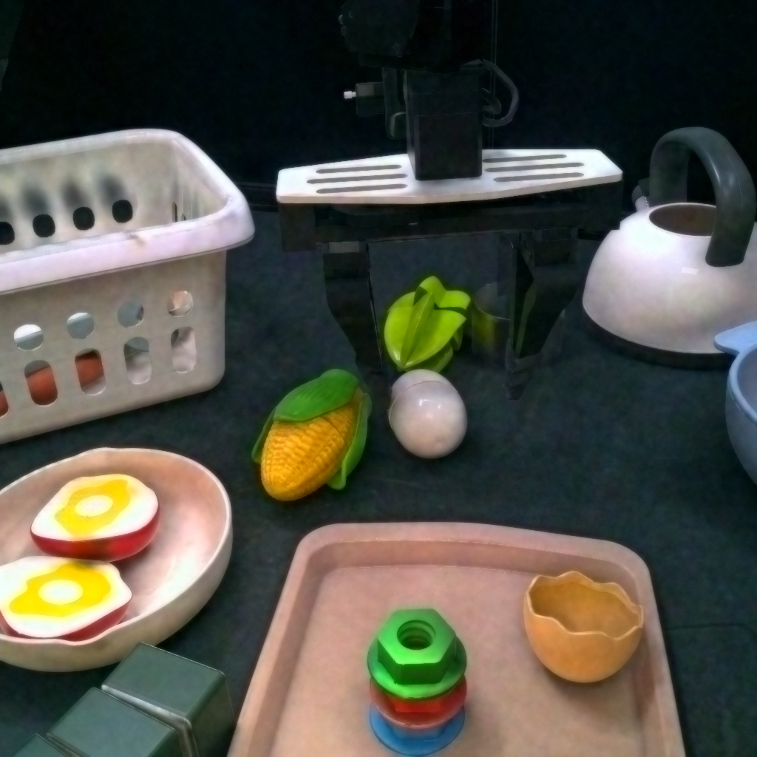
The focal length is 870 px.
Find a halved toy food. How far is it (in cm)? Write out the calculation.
Position in the image: (80, 522)
Edge pixels: (40, 510), (159, 522)
Apparent span = sqrt((159 - 40)**2 + (522 - 510)**2) = 120 px
Real span ~ 5.3 cm
Depth = focal length * real span / apparent span = 870 * 5.3 / 120 = 38.4 cm
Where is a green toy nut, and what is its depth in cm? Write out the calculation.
Position in the image: (440, 656)
Edge pixels: (384, 625), (449, 691)
Apparent span = sqrt((449 - 384)**2 + (691 - 625)**2) = 93 px
Real span ~ 3.0 cm
Depth = focal length * real span / apparent span = 870 * 3.0 / 93 = 28.1 cm
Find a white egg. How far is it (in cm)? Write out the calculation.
Position in the image: (422, 414)
Edge pixels: (417, 384), (441, 456)
Apparent span = sqrt((441 - 417)**2 + (456 - 384)**2) = 76 px
Real span ~ 3.8 cm
Depth = focal length * real span / apparent span = 870 * 3.8 / 76 = 43.5 cm
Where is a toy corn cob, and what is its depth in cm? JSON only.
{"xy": [310, 402], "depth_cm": 41.8}
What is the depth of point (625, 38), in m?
0.626
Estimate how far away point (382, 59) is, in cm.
36.2
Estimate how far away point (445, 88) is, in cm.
35.6
